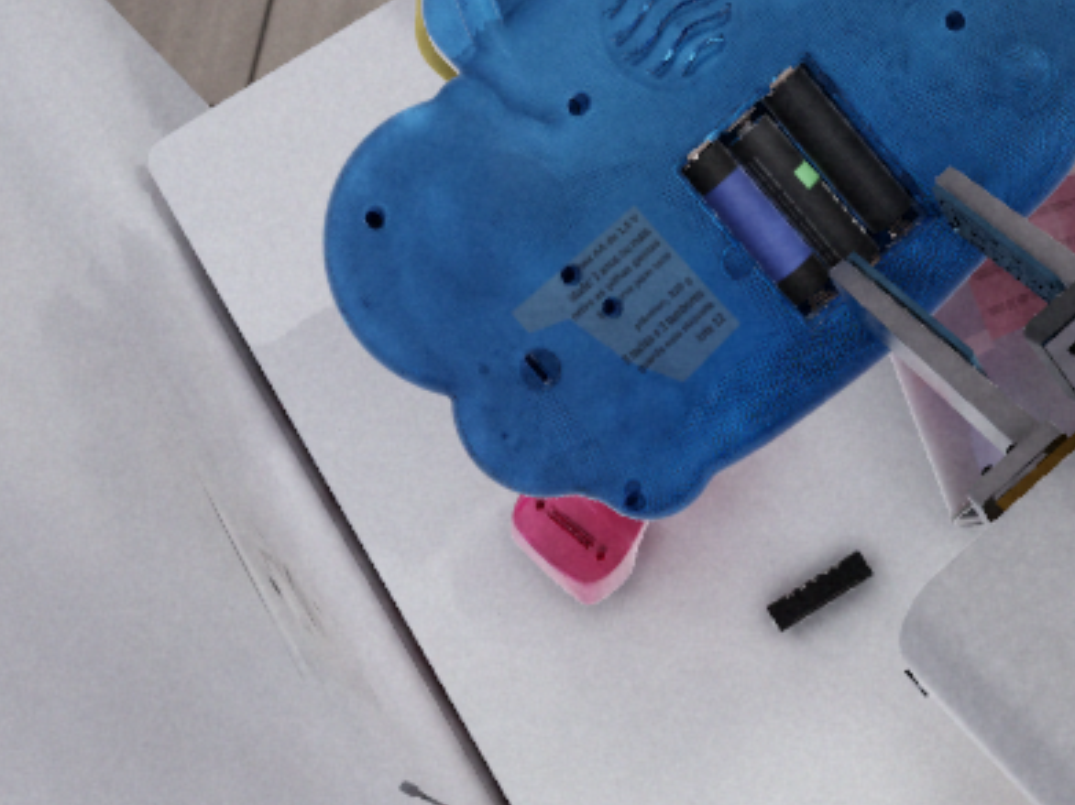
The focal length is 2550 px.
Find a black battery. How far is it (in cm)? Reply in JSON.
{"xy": [817, 141], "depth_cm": 69.5}
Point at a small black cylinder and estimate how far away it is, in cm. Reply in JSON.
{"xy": [839, 586], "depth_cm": 114.1}
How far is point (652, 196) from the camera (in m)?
0.686
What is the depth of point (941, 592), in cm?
58.3
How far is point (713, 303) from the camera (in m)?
0.690
